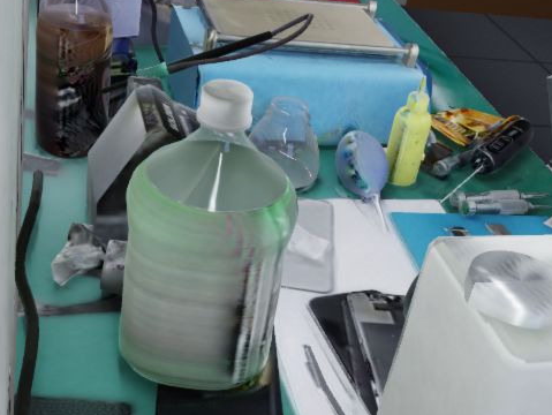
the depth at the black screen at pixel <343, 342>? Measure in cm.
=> 64.3 centimetres.
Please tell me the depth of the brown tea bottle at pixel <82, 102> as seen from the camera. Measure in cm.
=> 77.4 centimetres.
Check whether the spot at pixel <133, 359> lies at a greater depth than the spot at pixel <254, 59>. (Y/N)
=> N.
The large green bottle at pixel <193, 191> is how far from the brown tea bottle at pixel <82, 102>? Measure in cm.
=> 31.0 centimetres.
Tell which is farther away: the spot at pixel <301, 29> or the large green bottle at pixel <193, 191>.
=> The spot at pixel <301, 29>.
